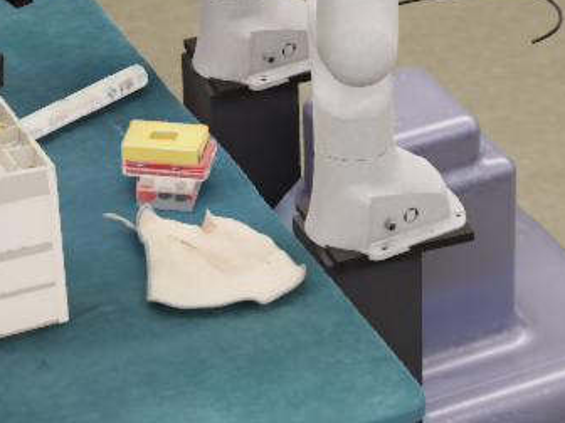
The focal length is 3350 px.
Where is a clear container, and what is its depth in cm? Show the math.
Position in the image: (163, 197)
Endpoints: (138, 191), (195, 196)
Size in pixels = √((195 - 138)² + (196 - 191)²) = 57 px
Physical size ≈ 8.2 cm
Distance = focal length × physical size / size in pixels = 3350 × 8.2 / 57 = 481.9 cm
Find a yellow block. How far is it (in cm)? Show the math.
Position in the image: (190, 141)
Endpoints: (122, 139), (206, 145)
Size in pixels = √((206 - 122)² + (145 - 139)²) = 84 px
Physical size ≈ 11.9 cm
Distance = focal length × physical size / size in pixels = 3350 × 11.9 / 84 = 474.6 cm
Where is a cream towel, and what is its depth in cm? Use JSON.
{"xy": [175, 271], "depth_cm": 457.0}
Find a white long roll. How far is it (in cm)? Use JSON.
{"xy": [76, 108], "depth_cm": 493.7}
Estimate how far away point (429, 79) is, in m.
4.980
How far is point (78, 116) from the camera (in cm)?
494.6
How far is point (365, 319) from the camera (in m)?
4.677
